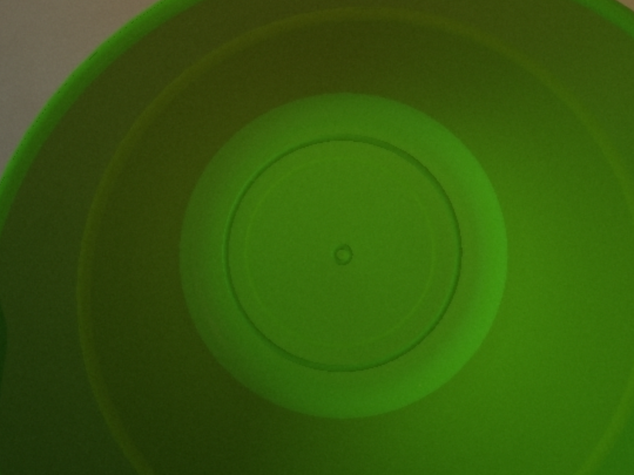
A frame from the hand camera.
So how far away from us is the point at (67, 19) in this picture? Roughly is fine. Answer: 8 inches
